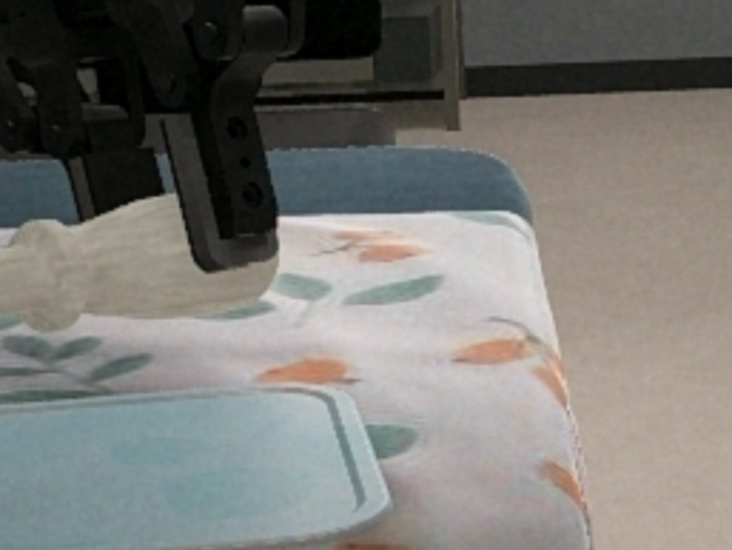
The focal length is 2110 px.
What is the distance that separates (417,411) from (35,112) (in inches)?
4.86

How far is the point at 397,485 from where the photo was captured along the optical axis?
0.478 meters

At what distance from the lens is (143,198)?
0.530 meters

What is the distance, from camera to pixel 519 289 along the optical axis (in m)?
0.646

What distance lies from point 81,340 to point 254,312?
0.053 m

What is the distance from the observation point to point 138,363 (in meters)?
0.591

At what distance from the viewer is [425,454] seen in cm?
49.4

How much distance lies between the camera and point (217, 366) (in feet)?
1.914

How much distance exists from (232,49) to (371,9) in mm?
1523

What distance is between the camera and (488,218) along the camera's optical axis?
2.463 ft

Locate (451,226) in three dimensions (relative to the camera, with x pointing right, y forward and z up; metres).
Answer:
(0.030, 0.740, 0.017)

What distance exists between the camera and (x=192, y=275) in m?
0.499

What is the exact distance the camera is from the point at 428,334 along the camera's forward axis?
0.603 meters

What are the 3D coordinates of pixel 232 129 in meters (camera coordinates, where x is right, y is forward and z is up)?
(-0.032, 0.500, 0.034)

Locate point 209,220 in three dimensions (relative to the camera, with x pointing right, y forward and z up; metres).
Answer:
(-0.037, 0.495, 0.013)
